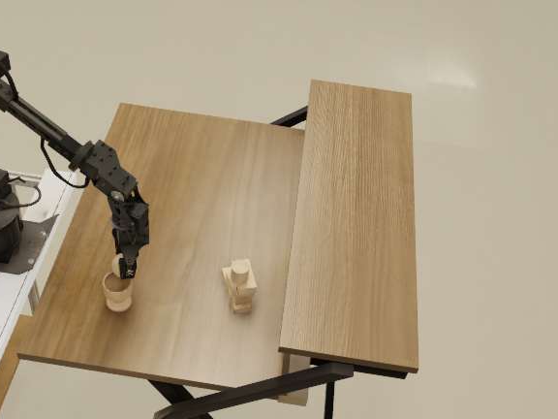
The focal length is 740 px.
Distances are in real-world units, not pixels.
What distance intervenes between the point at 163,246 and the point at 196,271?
8.0 cm

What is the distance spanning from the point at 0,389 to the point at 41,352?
62.9 cm

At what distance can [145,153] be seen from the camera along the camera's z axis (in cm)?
147.5

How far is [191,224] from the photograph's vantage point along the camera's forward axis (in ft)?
4.465

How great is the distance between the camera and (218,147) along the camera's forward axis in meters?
1.509

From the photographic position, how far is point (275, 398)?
3.782 feet

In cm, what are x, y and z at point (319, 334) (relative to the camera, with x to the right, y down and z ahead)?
(5.8, 18.0, 106.9)

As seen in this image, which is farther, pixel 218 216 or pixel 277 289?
pixel 218 216

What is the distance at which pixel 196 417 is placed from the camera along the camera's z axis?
123.2 cm

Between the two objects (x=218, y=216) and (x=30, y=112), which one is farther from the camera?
(x=218, y=216)

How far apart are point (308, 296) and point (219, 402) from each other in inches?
8.59

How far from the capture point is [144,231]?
1.105m

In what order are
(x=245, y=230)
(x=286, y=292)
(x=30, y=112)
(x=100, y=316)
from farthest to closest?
(x=245, y=230)
(x=100, y=316)
(x=286, y=292)
(x=30, y=112)

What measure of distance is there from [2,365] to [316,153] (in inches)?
37.26

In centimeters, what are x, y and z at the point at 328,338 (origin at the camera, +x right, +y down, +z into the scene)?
(7.2, 18.6, 106.5)

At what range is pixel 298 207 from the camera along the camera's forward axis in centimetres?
123.6

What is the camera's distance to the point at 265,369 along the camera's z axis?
46.15 inches
